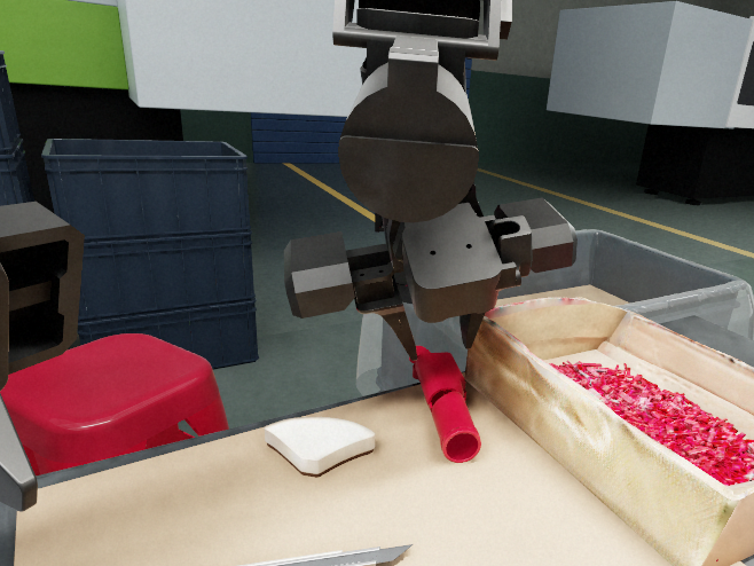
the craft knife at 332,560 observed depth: 27.5 cm
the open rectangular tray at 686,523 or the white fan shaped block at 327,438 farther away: the white fan shaped block
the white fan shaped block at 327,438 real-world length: 6.9 cm
